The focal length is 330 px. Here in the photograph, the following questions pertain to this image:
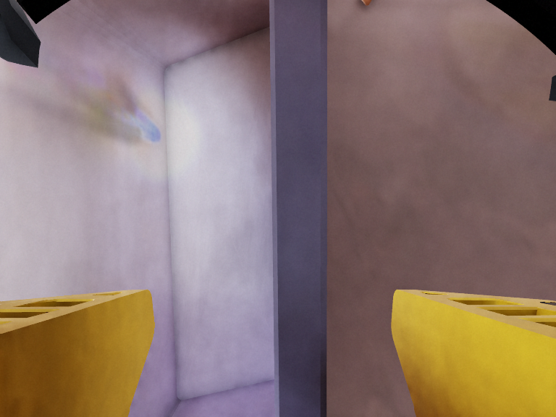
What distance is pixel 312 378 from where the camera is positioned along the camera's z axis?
102 millimetres

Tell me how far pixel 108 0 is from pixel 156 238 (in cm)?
18.4

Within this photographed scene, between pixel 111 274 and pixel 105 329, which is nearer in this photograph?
pixel 105 329

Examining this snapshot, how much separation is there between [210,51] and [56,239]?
0.680 ft

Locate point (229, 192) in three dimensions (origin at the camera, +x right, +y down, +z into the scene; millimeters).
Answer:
(-46, -15, 311)

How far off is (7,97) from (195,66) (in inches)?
6.66

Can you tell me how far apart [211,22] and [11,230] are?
206 millimetres

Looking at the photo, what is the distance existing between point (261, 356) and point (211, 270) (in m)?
0.098

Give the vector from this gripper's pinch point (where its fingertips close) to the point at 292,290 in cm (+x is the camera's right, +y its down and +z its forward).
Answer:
(0.6, -0.3, 0.5)

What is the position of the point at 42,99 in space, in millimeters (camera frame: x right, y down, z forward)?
(-133, -62, 185)

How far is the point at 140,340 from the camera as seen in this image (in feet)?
0.281

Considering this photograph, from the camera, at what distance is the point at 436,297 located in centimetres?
7.4

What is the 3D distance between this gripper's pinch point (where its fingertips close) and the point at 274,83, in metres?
0.065

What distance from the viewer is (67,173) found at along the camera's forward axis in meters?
0.202

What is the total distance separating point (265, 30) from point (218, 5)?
0.192 feet

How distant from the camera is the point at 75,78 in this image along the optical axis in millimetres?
208

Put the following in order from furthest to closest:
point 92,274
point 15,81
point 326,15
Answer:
1. point 92,274
2. point 15,81
3. point 326,15

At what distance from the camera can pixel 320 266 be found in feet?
0.323

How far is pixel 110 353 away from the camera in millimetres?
69

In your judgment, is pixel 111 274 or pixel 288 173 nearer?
pixel 288 173

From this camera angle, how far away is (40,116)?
18.4cm

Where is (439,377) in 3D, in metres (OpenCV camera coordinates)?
(0.033, 0.034, 0.066)

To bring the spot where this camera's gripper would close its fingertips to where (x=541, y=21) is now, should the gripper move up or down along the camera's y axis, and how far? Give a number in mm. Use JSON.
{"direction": "up", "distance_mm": 36}

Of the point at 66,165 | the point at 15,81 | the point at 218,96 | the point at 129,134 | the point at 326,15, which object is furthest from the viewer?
the point at 218,96

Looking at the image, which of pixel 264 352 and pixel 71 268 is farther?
pixel 264 352

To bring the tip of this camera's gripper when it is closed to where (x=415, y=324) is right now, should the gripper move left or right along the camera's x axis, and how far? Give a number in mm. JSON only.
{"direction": "right", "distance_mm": 34}

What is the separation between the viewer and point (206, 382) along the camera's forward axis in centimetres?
33.1
